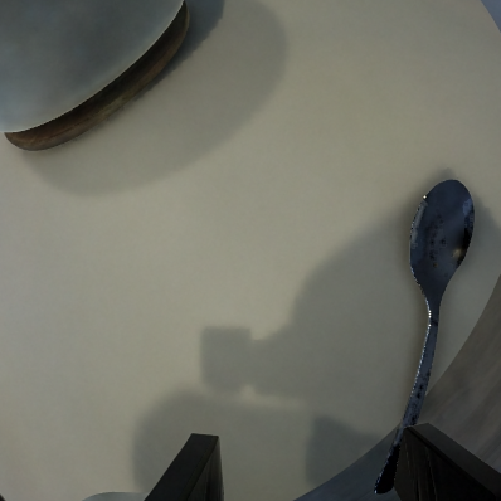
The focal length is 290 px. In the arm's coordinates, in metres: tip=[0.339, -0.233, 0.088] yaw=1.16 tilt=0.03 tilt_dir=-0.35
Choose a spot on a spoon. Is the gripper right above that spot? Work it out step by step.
Spoon: at (441, 229)
Spot straight below the gripper: (295, 384)
Gap right in the picture ≈ 0.078 m
Gap up in the picture ≈ 0.079 m
Picture right, in the arm's axes = (cos(yaw), sin(yaw)) = (cos(1.16), sin(1.16)) = (0.399, 0.917)
Picture up, in the arm's axes = (-sin(yaw), cos(yaw)) = (-0.917, 0.399)
Move = gap right · picture right + gap up · picture up = 0.078 · (0.399, 0.917) + 0.079 · (-0.917, 0.399) = (-0.041, 0.103) m
Target = tip + move = (0.339, -0.233) + (-0.041, 0.103) = (0.298, -0.130) m
Distance to move = √((-0.041)² + 0.103²) = 0.111 m
Lined up (within 0.02 m)? 0.111 ≥ 0.02, so no
